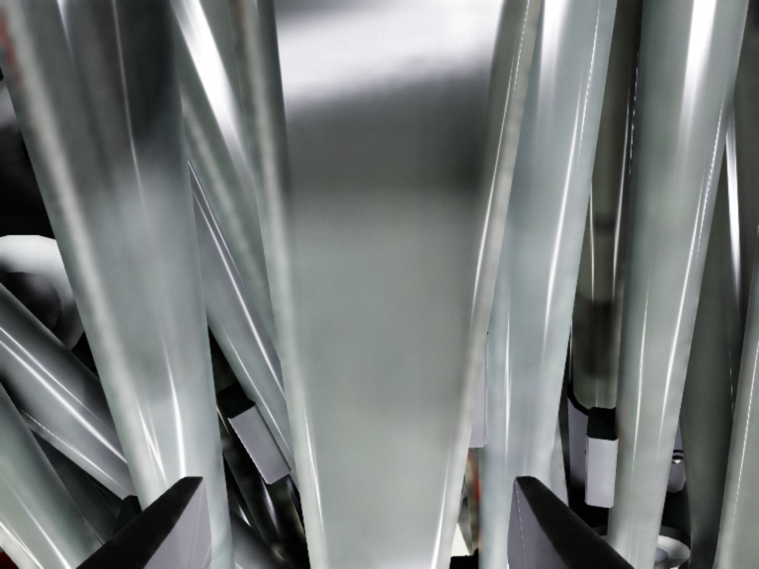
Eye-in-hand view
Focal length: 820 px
Shift needed to aim at pixel (180,302), excluding any forward motion? No need to be exact. Reply in plain English.
2 centimeters to the left and 3 centimeters up in the gripper's frame.
Shift needed to aim at pixel (263,275), excluding any forward motion? No need to be exact. Reply in plain English.
2 centimeters to the left and 2 centimeters up in the gripper's frame.
Need to know: does aligning with pixel (256,354) require a leftward move of the jaws?
Yes
Is pixel (263,275) beyond where the jaws end up after a 2 centimeters advance along their pointing direction?
Yes
